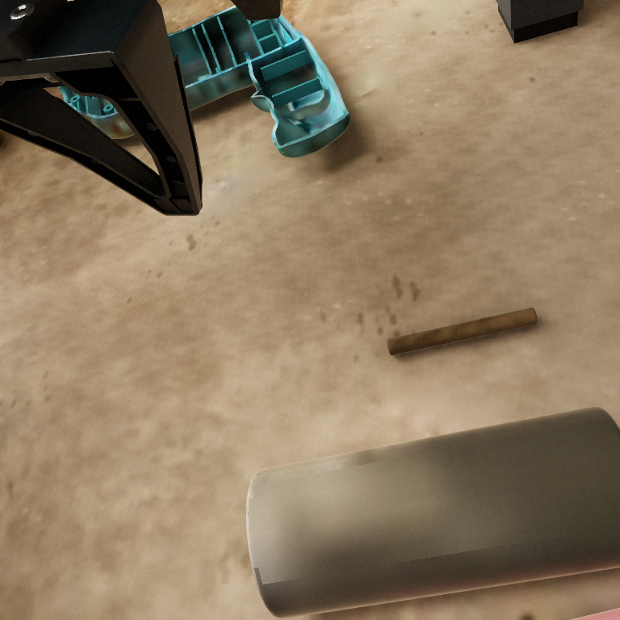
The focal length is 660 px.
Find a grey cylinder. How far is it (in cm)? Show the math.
Position in the image: (317, 530)
Edges: (426, 437), (449, 593)
Size in pixels = √((449 − 426)² + (593 − 437)²) = 158 px
Real size ≈ 5.0 cm
Depth = focal length × real size / size in pixels = 660 × 5.0 / 158 = 20.9 cm
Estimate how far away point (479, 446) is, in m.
0.217
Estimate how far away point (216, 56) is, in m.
0.473
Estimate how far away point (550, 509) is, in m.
0.201
